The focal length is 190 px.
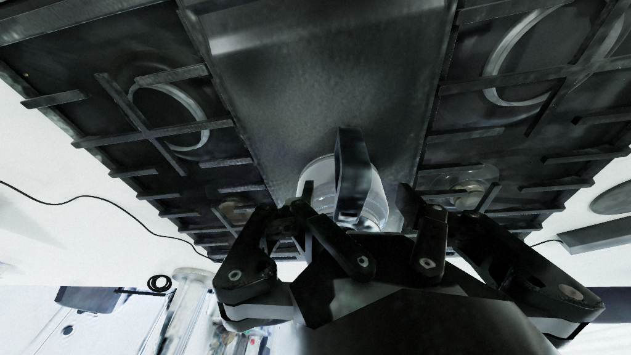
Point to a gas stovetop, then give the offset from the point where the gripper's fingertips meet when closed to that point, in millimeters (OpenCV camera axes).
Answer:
(595, 41), offset (210, -128, -9)

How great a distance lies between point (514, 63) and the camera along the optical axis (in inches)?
8.63

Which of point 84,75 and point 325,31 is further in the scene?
point 84,75

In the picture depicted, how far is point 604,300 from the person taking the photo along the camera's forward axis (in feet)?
2.473

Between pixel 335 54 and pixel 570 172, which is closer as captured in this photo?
pixel 335 54

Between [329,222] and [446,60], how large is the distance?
8.51 inches

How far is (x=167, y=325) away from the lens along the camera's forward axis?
58.6cm

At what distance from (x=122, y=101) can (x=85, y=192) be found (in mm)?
325

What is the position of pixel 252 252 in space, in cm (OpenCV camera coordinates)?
(-2.8, 3.3, 8.3)

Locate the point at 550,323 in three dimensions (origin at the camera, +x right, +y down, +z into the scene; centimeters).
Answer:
(8.7, 5.4, 6.9)

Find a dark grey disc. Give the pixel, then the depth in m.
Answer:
[620, 199], 0.327 m

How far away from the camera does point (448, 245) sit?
41.7 centimetres

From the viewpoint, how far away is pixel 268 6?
164 millimetres

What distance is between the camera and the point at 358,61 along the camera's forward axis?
0.187 metres

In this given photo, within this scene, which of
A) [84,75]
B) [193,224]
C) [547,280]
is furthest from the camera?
[193,224]

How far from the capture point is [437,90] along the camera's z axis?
20.1 cm

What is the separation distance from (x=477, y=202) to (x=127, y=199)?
708 mm

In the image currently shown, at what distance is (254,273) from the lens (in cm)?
7.3

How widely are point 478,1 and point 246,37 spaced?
0.799ft
